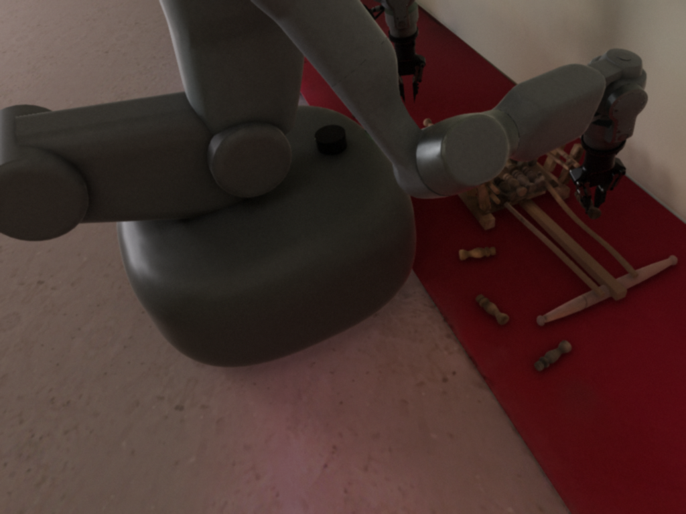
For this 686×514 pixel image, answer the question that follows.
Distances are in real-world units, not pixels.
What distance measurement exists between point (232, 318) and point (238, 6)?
474mm

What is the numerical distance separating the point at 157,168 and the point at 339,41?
0.434 meters

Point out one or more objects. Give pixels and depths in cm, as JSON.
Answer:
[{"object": "turned wooden spindle", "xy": [486, 302], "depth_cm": 110.9}, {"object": "wooden cart", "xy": [480, 209], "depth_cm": 126.6}]

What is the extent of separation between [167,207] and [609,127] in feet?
2.415

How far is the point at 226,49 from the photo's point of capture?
0.825 meters

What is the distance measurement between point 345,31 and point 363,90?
67 mm

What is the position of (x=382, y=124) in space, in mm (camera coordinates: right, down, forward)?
(47, -158, 687)

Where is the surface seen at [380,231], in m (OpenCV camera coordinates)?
(0.064, -0.045, 0.993)

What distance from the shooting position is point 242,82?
0.871 m

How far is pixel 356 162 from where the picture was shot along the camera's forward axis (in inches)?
42.67

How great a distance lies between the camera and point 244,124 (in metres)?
0.922

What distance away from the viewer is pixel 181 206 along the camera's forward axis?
3.284ft

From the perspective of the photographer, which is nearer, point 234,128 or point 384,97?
point 384,97

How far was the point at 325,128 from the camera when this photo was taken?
112.3cm

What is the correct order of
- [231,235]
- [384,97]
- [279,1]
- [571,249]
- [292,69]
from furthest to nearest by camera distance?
[571,249] → [231,235] → [292,69] → [384,97] → [279,1]

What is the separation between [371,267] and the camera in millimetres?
996

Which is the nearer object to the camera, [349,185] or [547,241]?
[349,185]

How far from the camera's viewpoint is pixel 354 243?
3.184 feet
